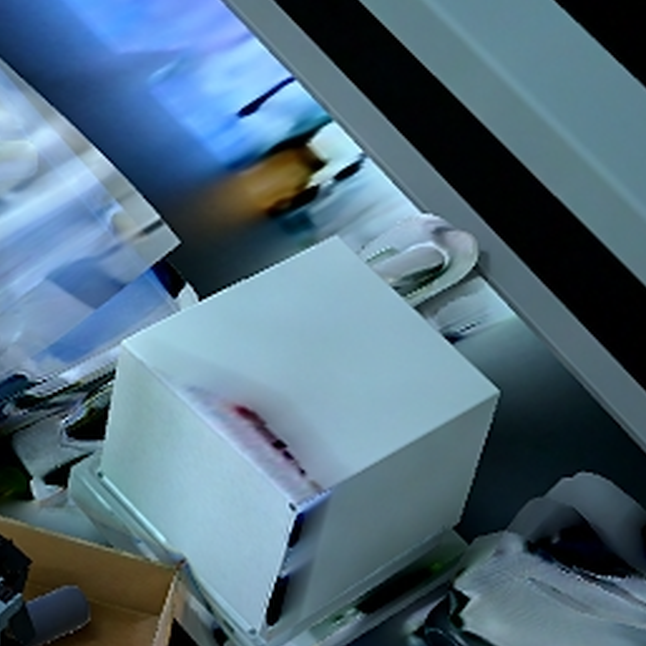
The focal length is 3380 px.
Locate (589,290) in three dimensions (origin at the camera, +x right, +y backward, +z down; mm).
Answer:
(241, -3075, -30)

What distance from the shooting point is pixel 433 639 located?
2.770m

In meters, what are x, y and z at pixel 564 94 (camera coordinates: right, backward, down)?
(0.117, -1.645, -0.111)

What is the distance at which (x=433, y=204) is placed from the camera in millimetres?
3101

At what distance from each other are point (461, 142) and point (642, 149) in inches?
60.60

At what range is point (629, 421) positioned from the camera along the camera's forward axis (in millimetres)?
2975

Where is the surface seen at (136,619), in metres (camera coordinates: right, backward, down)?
(-0.151, -2.744, 0.241)

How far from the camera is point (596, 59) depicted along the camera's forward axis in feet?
5.465

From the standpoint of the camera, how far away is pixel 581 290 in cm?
307.3

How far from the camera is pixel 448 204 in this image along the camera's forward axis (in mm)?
3104

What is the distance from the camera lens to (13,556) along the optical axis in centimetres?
244.8

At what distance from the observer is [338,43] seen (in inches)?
126.83

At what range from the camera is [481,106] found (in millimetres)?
1671
